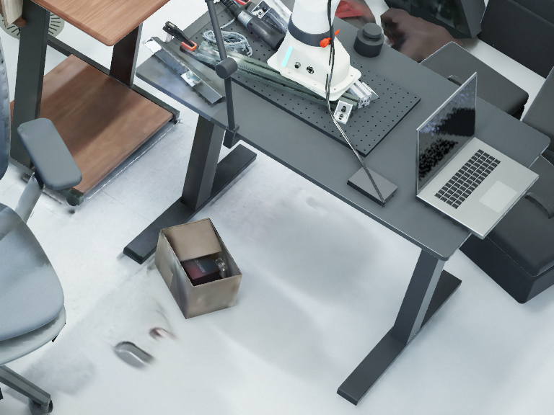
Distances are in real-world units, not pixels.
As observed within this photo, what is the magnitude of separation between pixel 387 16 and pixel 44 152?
6.828 ft

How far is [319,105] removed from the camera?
4703 mm

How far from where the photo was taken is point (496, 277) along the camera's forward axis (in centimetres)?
533.6

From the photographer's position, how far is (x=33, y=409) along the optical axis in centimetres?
468.2

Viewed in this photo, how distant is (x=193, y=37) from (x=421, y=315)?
104.3 centimetres

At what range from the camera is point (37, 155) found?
4.25 m

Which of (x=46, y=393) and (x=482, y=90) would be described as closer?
(x=46, y=393)

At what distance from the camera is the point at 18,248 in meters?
4.38

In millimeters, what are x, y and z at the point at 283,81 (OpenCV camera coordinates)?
(17, -340, 4694)

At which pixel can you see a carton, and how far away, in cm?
[206,300], 501.7 cm

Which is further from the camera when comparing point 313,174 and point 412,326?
point 412,326

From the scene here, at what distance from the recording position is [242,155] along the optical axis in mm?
5501

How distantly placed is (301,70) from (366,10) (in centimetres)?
133.9

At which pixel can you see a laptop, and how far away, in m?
(448, 181), 4.580 m

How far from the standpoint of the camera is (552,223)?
17.428 feet

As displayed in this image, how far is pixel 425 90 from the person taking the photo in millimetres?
4842

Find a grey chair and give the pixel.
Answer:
(45,317)

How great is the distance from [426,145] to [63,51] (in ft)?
5.42

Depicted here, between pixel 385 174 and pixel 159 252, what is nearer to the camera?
pixel 385 174

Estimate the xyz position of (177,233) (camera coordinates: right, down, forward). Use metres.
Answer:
(-0.289, 0.075, 5.077)
